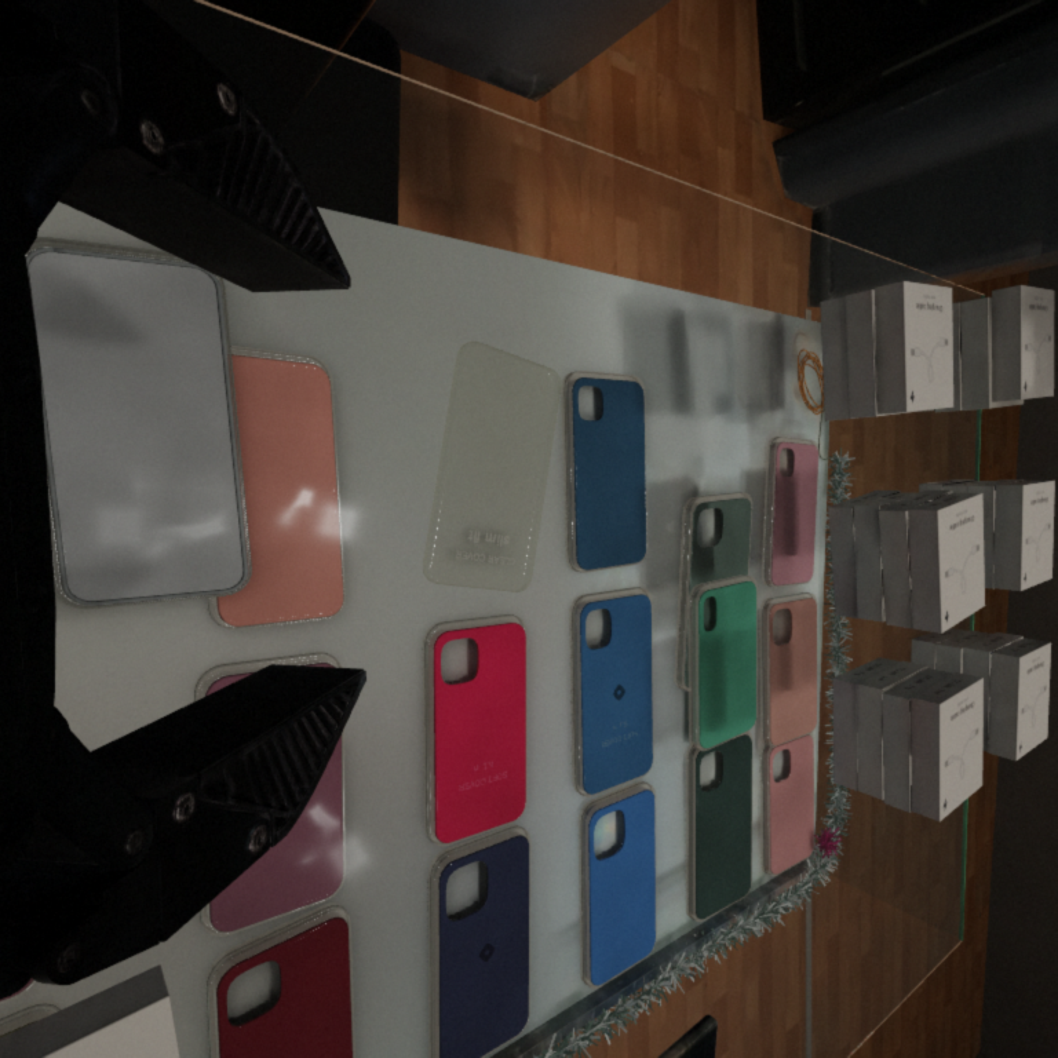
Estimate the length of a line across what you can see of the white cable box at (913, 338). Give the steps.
Actual size ≈ 7.9 cm
Edge pixels: (912, 282), (916, 410)
Size in pixels = sqrt((916 - 912)^2 + (410 - 282)^2) = 128 px
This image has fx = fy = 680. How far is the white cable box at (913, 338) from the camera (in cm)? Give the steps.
Distance = focal length * actual size / size in pixels = 680 * 7.9 / 128 = 42.0 cm
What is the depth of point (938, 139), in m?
1.67
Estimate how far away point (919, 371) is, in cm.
43.8
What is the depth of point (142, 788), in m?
0.11
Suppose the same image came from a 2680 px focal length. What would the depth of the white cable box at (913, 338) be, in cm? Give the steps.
Distance = focal length * actual size / size in pixels = 2680 * 7.9 / 128 = 165.4 cm
